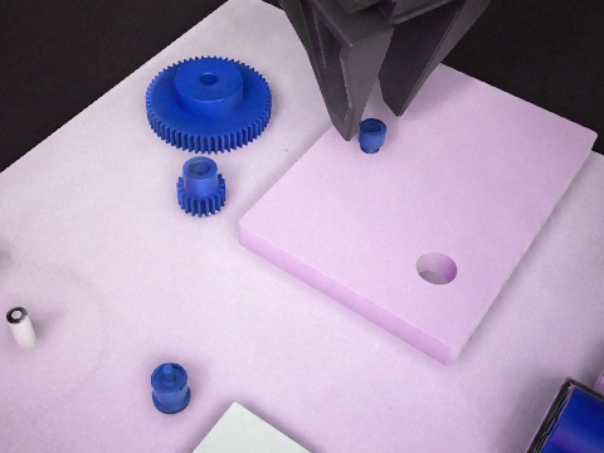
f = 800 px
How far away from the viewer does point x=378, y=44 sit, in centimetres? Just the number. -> 29.3
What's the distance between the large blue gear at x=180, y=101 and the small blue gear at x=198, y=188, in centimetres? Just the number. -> 5.8
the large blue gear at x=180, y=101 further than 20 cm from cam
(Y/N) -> Y.
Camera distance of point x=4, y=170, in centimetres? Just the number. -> 37.0
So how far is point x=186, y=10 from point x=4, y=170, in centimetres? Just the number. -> 15.6
